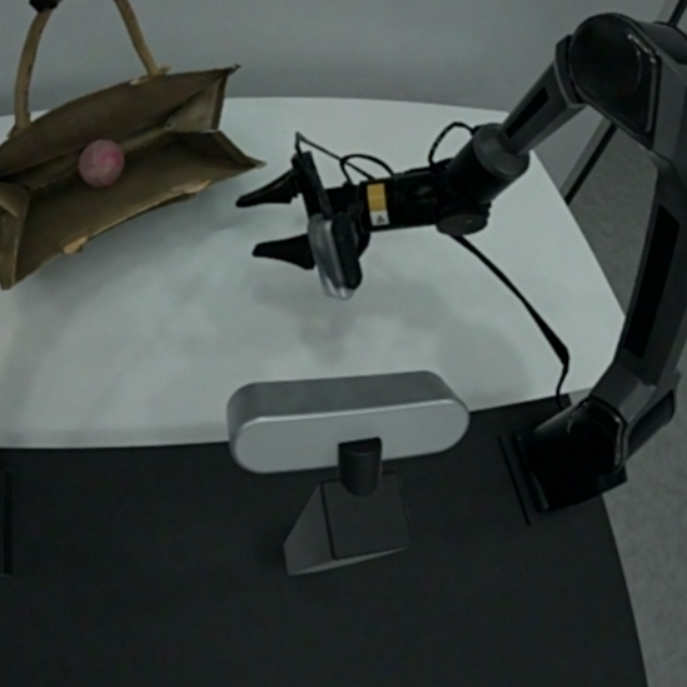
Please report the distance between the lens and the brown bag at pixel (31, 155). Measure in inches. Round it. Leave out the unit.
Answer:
20
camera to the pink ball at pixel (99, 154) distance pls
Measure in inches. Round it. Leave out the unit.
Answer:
23
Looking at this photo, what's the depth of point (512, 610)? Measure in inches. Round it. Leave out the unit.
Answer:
16
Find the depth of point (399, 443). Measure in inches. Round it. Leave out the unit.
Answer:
7
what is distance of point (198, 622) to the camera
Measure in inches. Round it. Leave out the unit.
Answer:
15
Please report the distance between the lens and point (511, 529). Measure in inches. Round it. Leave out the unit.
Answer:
18
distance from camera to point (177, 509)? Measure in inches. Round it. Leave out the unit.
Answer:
17
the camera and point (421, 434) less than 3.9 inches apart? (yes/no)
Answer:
no
